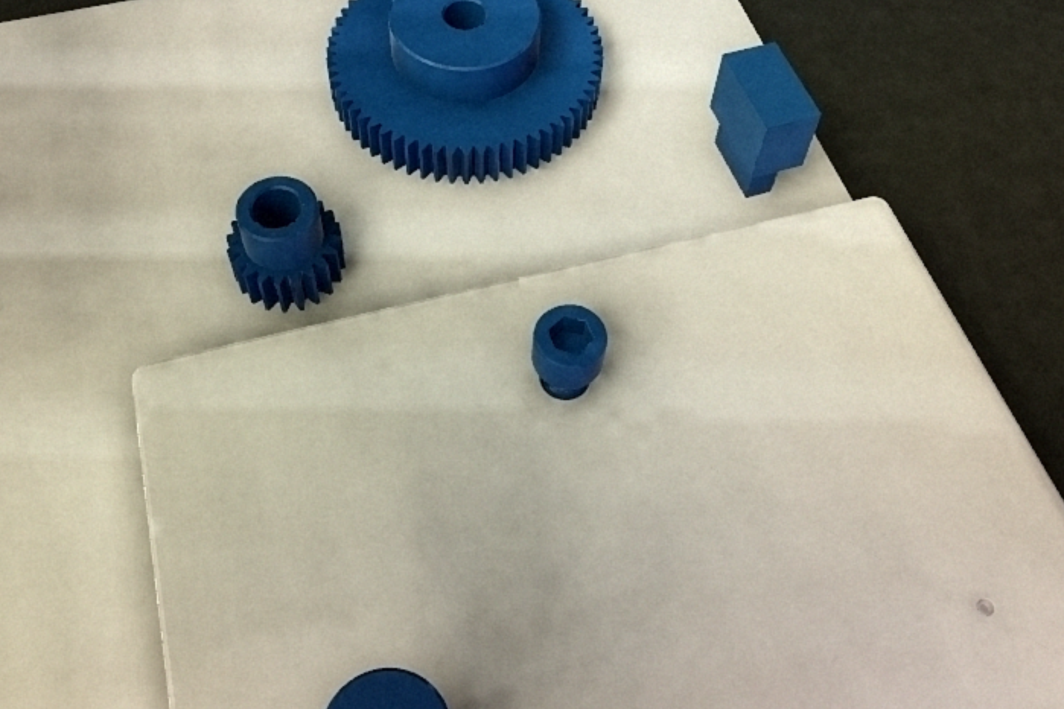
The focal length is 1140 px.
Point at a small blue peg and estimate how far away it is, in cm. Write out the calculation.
Location: (567, 349)
Edges: (531, 352), (605, 352)
Size in the image = 605 − 531 = 74 px
Actual size ≈ 1.3 cm
Depth = focal length × actual size ÷ size in the image = 1140 × 1.3 ÷ 74 = 20.0 cm
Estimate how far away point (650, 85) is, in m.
0.27
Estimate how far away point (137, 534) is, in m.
0.20
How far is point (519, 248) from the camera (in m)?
0.24
